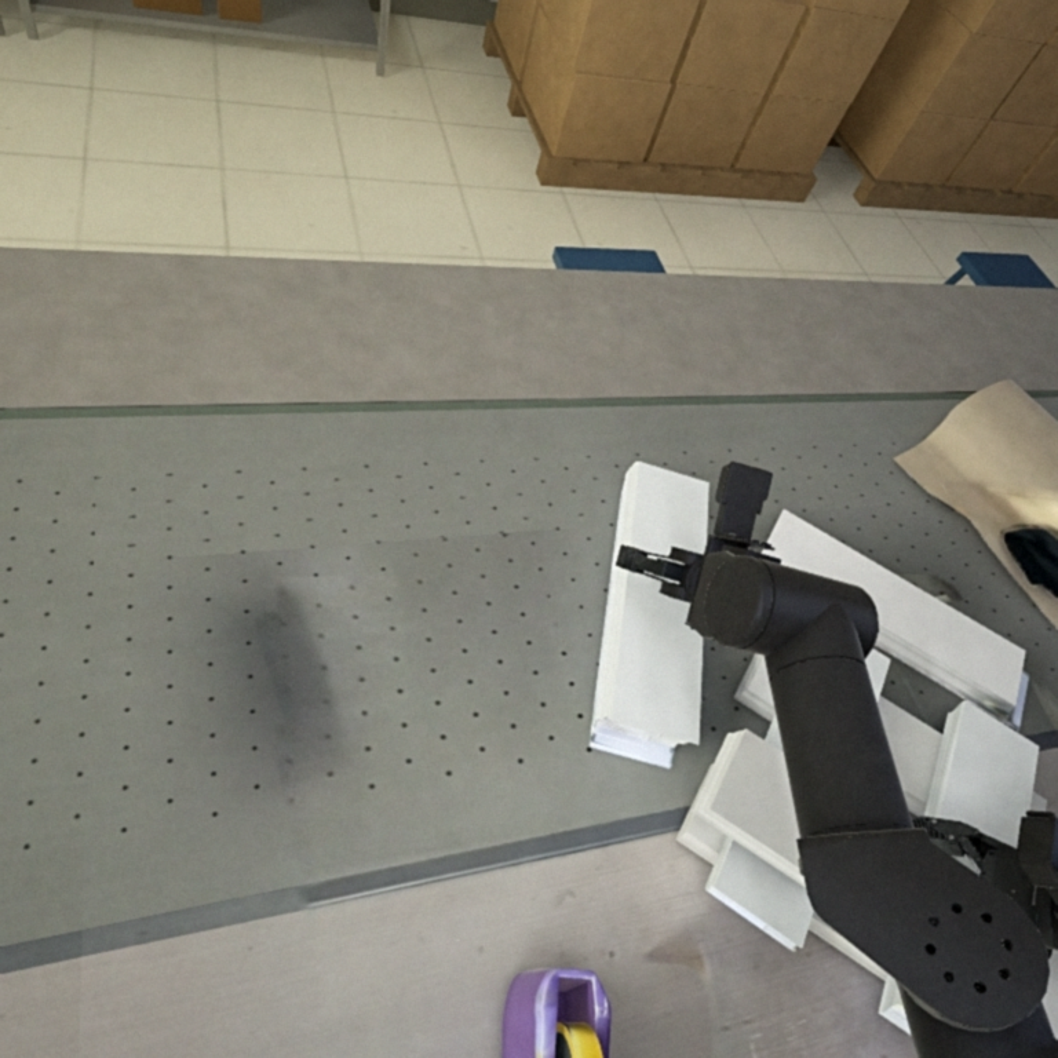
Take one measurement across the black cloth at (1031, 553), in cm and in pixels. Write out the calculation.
True span ≈ 9.0 cm
Endpoints: (1031, 527), (1031, 584)
Span in the image = 584 − 527 = 57 px
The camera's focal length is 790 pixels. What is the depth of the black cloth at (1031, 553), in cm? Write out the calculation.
Distance from the camera = focal length × true span ÷ span in the image = 790 × 9.0 ÷ 57 = 124.7 cm
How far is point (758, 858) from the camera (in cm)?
81.4
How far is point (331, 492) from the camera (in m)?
1.017
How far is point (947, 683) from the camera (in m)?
1.071
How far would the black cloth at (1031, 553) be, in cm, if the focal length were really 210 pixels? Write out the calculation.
Distance from the camera = focal length × true span ÷ span in the image = 210 × 9.0 ÷ 57 = 33.2 cm
